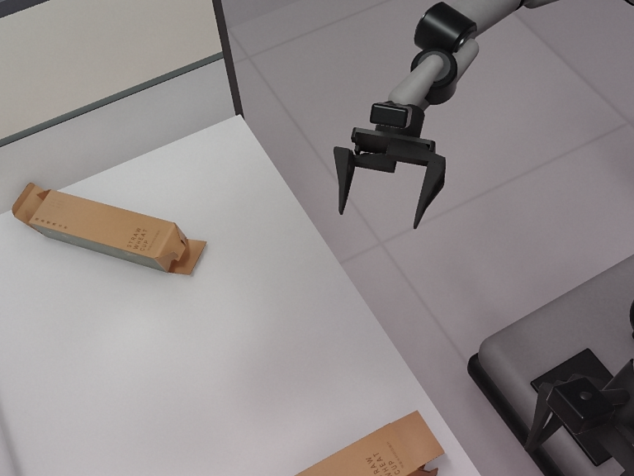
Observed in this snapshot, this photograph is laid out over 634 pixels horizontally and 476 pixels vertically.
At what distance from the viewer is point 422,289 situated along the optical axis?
1954 millimetres

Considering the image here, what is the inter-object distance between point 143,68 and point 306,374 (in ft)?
1.624

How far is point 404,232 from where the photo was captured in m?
2.053

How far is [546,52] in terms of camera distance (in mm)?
2391

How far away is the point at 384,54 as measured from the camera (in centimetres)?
242.8

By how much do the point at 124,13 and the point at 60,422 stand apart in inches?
21.34

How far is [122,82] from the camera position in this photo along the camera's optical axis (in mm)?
1148

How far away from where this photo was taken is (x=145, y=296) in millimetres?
1125

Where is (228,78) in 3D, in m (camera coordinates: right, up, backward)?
(-0.138, 0.247, -1.242)

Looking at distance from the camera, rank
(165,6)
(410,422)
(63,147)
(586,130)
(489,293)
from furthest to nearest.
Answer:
(586,130), (489,293), (63,147), (165,6), (410,422)

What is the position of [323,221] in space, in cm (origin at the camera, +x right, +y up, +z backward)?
(1.6, 4.2, -208.8)

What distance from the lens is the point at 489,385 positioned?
1699 mm

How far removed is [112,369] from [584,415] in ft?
2.063

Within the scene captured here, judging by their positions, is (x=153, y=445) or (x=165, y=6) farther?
(x=165, y=6)

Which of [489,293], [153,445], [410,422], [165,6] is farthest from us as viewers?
[489,293]

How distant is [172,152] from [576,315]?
926 millimetres

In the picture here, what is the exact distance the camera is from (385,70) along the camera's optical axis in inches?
94.00

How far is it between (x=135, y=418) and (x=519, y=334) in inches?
36.05

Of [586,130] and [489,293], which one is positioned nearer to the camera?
[489,293]

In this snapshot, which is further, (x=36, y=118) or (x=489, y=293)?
(x=489, y=293)

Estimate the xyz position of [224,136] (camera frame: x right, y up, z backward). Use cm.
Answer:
(-15.0, 16.3, -128.6)

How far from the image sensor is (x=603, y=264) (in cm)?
196.3

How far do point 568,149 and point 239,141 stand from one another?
47.73 inches
